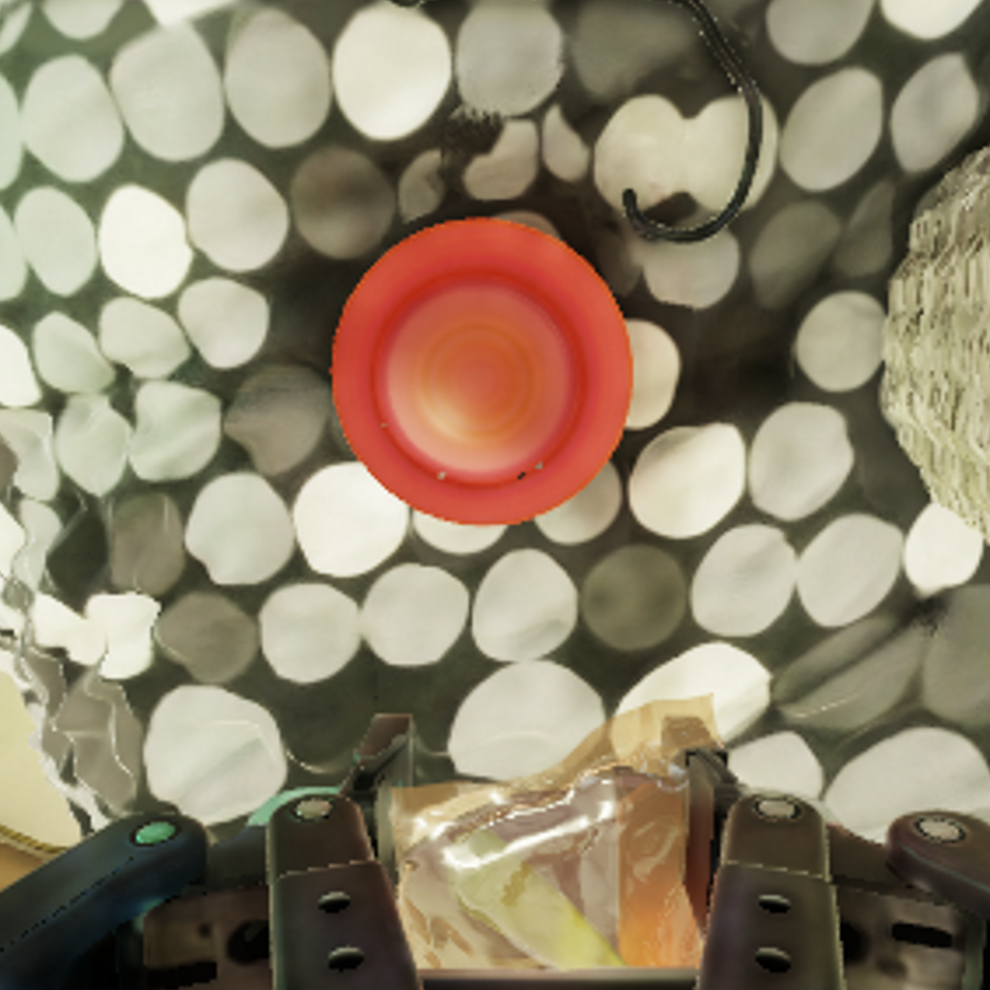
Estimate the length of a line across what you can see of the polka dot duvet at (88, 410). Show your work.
Actual size ≈ 23.4 cm
Endpoints: (22, 130), (144, 646)
Apparent size = √((144 - 22)² + (646 - 130)²) = 530 px
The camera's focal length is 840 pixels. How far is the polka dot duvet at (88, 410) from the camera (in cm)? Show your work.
Depth = focal length × actual size / apparent size = 840 × 23.4 / 530 = 37.1 cm
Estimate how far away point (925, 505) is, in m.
0.392
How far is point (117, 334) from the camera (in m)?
0.370
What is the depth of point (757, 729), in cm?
42.5
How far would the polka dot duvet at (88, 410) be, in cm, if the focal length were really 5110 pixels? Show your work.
Depth = focal length × actual size / apparent size = 5110 × 23.4 / 530 = 225.6 cm
